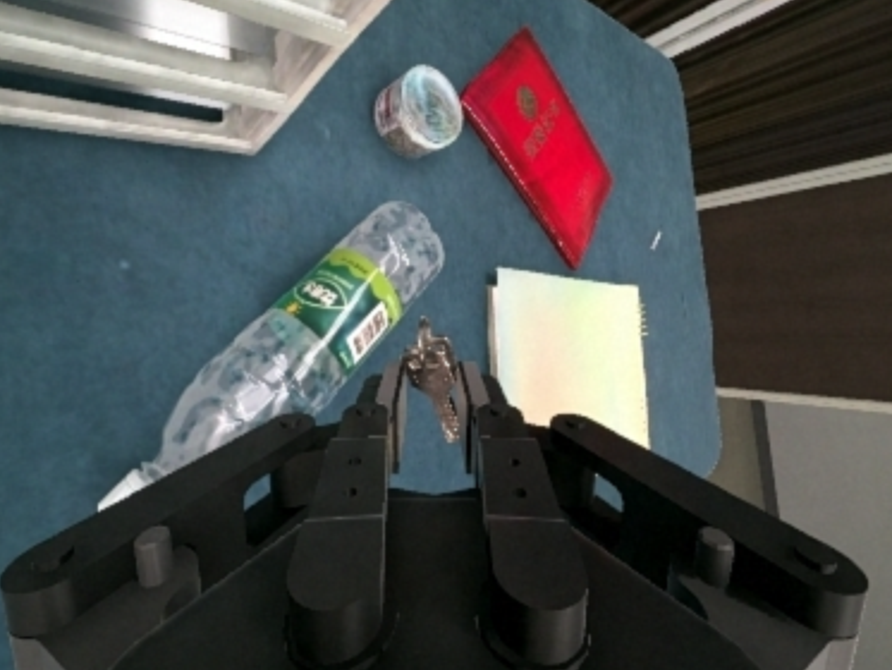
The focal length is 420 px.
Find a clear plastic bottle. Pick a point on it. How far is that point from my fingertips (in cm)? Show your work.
Where the fingertips would meet: pixel (431, 395), depth ~ 15.1 cm
Clear plastic bottle: pixel (225, 407), depth ~ 19.6 cm
Ahead = object depth - fingertip depth = 19.6 - 15.1 = 4.5 cm
Right of the fingertips ~ -9.5 cm
Down from the fingertips ~ 1.8 cm
Total distance = sqrt(ahead**2 + right**2 + down**2) = sqrt(4.5**2 + (-9.5)**2 + 1.8**2) = 10.7 cm
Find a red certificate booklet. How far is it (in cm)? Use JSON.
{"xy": [503, 94], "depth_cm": 41.4}
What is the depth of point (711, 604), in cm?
6.7
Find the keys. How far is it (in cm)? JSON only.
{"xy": [438, 374], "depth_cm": 14.7}
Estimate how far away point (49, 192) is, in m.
0.20
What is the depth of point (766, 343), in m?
1.07
